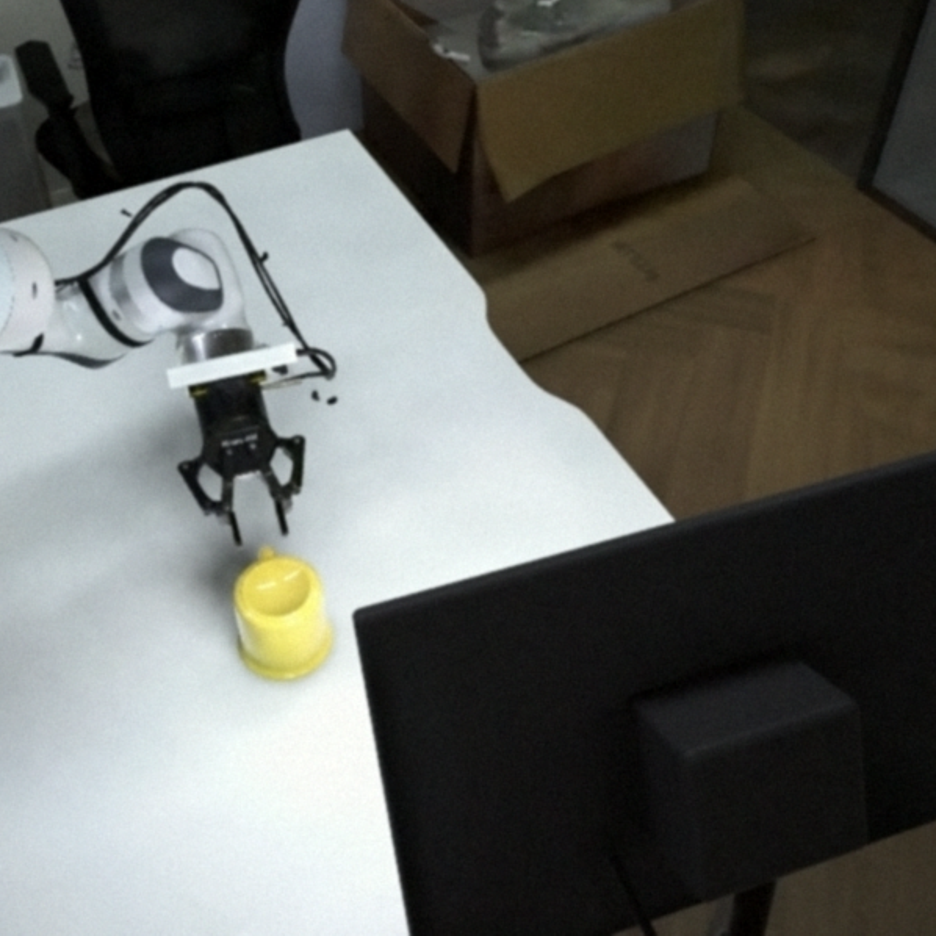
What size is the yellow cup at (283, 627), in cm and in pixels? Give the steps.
Physical size ≈ 12.2 cm
Opposite edges: (278, 555), (287, 680)
Size in the image = √((287 − 278)² + (680 − 555)²) = 125 px
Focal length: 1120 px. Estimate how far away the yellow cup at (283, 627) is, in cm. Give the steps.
Distance from the camera = focal length × physical size ÷ size in the image = 1120 × 12.2 ÷ 125 = 109.3 cm
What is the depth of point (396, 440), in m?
1.334
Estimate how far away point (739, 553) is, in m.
0.549
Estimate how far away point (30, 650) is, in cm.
114.7
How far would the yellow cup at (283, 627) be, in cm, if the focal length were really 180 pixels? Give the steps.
Distance from the camera = focal length × physical size ÷ size in the image = 180 × 12.2 ÷ 125 = 17.6 cm
